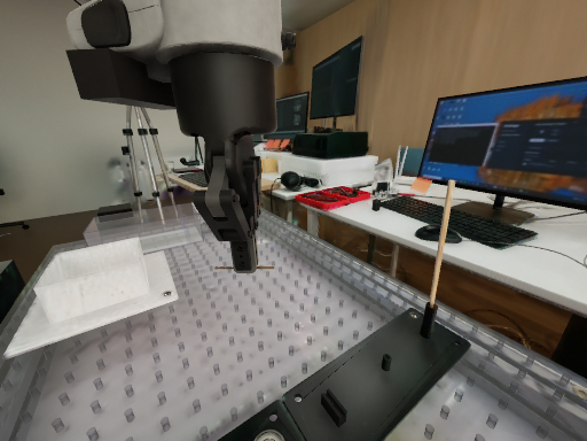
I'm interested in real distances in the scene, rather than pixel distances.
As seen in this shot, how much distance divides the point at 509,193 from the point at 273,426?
917mm

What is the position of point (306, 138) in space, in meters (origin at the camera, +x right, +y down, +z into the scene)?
(0.076, -0.473, 1.368)

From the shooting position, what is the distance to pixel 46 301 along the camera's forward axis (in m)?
0.285

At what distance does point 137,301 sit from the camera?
0.332m

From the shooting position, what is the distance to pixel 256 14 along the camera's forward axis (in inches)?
5.46

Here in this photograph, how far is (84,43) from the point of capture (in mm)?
146

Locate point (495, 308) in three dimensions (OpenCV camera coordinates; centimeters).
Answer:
(119.0, 51.6, 139.5)

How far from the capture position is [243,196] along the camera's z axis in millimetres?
188

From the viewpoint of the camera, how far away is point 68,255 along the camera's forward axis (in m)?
0.366

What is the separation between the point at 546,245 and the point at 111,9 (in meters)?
0.904

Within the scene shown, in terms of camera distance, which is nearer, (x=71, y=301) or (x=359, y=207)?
(x=71, y=301)

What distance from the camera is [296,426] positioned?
0.188 metres

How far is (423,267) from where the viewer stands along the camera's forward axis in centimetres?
183.0

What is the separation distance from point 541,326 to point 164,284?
1.822 m

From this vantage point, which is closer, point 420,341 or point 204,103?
point 204,103

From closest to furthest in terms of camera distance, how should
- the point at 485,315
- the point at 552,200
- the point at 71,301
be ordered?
the point at 71,301, the point at 552,200, the point at 485,315

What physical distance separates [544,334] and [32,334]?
74.53 inches
